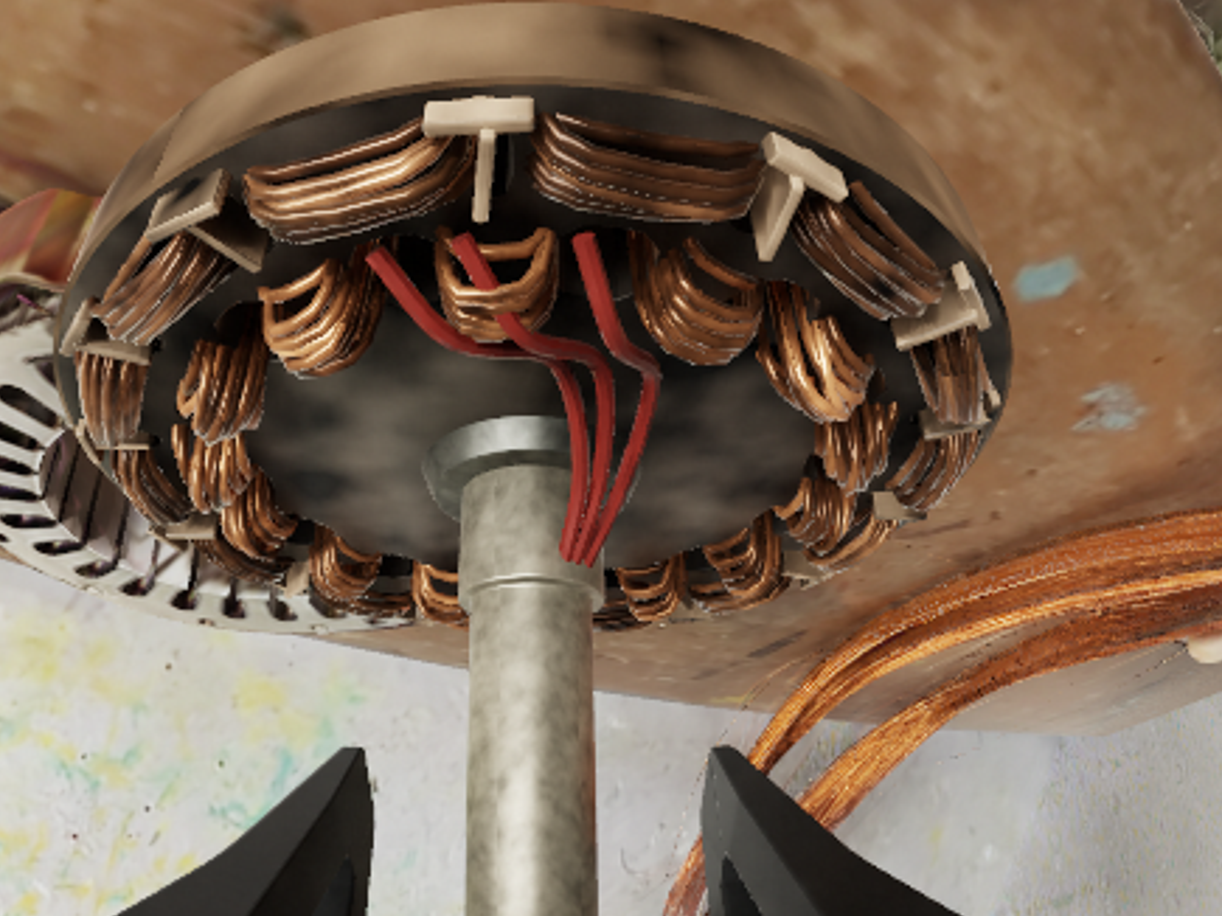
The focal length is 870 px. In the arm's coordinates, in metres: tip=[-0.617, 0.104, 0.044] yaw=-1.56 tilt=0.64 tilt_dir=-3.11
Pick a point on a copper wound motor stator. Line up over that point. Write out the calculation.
Copper wound motor stator: pixel (434, 279)
Going straight down, the gripper lands at: (533, 515)
Gap right in the image: about -0.011 m
Gap up in the image: about 0.045 m
Image right, in the arm's axes = (cos(yaw), sin(yaw)) = (cos(-1.56), sin(-1.56)) = (0.011, -1.000)
Image up, in the arm's axes = (-sin(yaw), cos(yaw)) = (1.000, 0.011)
Move = gap right * image right + gap up * image up = -0.011 * (0.011, -1.000) + 0.045 * (1.000, 0.011) = (0.045, 0.011) m
New position = tip + move = (-0.617, 0.104) + (0.045, 0.011) = (-0.572, 0.115) m
Distance to move = sqrt(0.045^2 + 0.011^2) = 0.046 m
Already lined up (within 0.02 m)? 0.046 >= 0.02, so no
